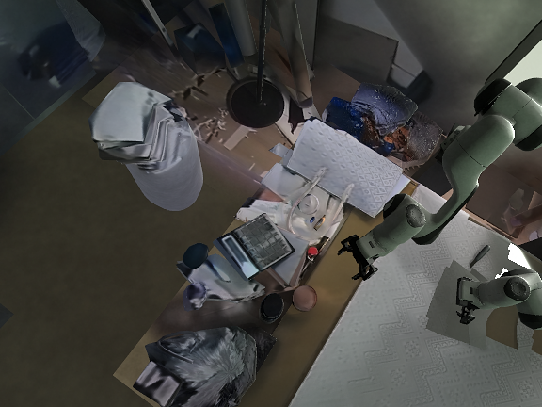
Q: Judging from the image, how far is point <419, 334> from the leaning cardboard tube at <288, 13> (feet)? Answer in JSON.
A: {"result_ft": 5.8}
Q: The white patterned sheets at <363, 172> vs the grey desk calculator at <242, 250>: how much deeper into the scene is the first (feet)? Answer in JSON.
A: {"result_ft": 0.8}
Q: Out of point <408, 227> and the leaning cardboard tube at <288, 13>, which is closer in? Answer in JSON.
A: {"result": "point <408, 227>"}
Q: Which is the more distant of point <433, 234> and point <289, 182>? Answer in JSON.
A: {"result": "point <289, 182>"}
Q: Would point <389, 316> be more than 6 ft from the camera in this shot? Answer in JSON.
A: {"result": false}
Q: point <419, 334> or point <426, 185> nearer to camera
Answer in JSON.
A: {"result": "point <419, 334>"}
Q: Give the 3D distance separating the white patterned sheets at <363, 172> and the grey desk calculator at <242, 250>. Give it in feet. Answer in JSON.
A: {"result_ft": 2.0}
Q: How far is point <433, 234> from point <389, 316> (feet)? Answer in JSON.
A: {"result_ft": 1.3}
